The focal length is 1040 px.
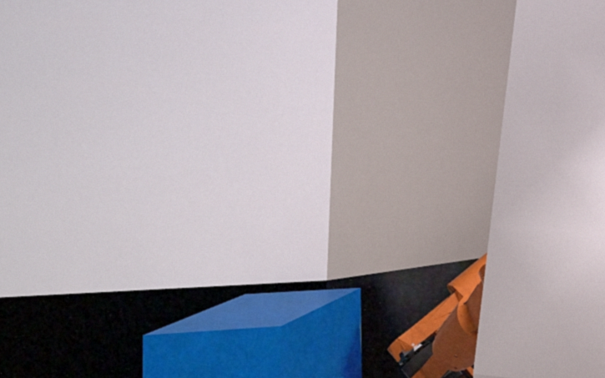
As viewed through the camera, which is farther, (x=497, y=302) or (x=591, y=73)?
(x=591, y=73)

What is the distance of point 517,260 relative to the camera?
79.6 centimetres

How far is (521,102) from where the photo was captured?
0.89 metres

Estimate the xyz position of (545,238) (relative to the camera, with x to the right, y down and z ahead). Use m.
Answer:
(0.190, 0.038, 0.804)

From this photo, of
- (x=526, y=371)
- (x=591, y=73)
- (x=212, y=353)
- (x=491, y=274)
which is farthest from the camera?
(x=212, y=353)

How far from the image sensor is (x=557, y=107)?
2.881ft

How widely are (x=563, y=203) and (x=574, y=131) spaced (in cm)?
7.4

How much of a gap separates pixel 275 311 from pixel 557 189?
807 millimetres

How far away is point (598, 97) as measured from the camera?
0.88 m

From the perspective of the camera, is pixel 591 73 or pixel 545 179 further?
pixel 591 73

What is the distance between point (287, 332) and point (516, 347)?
0.79 m

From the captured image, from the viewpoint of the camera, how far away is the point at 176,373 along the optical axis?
1.46m

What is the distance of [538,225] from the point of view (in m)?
0.81

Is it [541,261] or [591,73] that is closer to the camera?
[541,261]

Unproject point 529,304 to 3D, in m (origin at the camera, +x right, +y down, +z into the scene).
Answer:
(0.170, 0.086, 0.773)

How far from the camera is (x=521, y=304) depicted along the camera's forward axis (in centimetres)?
77.3

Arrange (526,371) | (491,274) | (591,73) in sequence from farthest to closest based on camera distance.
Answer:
(591,73) → (491,274) → (526,371)

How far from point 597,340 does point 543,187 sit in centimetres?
14.2

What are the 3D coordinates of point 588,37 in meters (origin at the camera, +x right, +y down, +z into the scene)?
(0.255, -0.136, 0.919)

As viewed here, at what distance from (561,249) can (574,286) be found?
34mm

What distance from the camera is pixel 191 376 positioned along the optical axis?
57.89 inches

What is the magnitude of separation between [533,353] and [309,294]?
943 mm

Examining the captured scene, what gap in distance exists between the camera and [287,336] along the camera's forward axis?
1.52 metres
